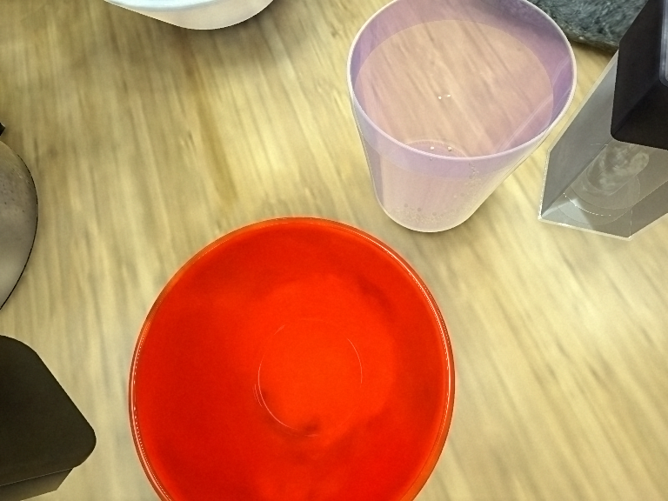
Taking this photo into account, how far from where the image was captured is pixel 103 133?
24.4 centimetres

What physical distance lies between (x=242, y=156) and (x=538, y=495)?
0.213 meters

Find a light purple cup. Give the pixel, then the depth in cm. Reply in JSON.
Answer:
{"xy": [433, 80], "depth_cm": 18.5}

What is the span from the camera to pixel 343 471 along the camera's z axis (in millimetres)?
153

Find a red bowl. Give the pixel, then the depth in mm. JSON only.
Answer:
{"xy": [328, 322], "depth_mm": 190}

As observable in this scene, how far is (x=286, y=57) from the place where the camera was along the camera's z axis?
0.825 feet

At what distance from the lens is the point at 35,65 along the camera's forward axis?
268mm

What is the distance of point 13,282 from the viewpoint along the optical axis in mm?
211

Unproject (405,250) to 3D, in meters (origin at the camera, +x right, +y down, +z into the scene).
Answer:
(0.036, 0.000, 0.202)

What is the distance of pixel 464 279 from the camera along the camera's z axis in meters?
0.194

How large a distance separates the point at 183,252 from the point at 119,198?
0.053 metres

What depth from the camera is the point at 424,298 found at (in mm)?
139

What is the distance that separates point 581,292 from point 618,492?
0.081m

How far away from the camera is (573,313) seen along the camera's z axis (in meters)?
0.185

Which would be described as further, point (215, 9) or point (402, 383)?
point (215, 9)

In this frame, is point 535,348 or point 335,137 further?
point 335,137

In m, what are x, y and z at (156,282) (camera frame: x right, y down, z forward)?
(-0.091, 0.016, 0.208)

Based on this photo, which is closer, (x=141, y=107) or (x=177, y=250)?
(x=177, y=250)

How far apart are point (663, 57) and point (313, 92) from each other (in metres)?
0.169
